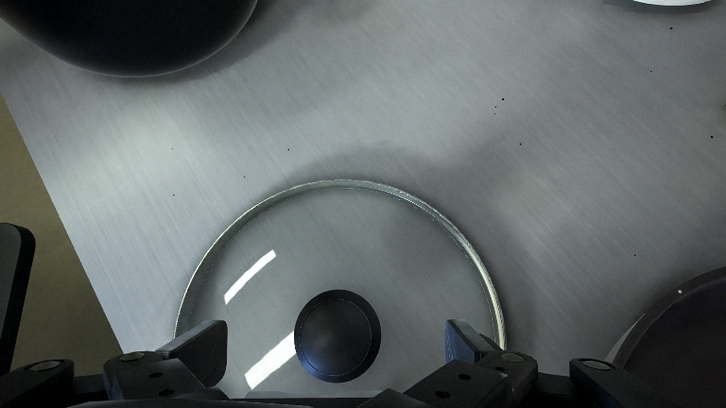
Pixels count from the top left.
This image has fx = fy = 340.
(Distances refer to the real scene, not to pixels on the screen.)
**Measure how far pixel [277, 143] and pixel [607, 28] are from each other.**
about 36.4 centimeters

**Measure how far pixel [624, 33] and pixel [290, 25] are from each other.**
about 35.1 centimeters

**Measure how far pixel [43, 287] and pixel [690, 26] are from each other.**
about 171.6 centimeters

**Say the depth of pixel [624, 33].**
about 36.1 centimeters

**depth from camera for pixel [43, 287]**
about 117.5 centimeters

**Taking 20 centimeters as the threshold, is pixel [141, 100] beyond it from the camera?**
yes

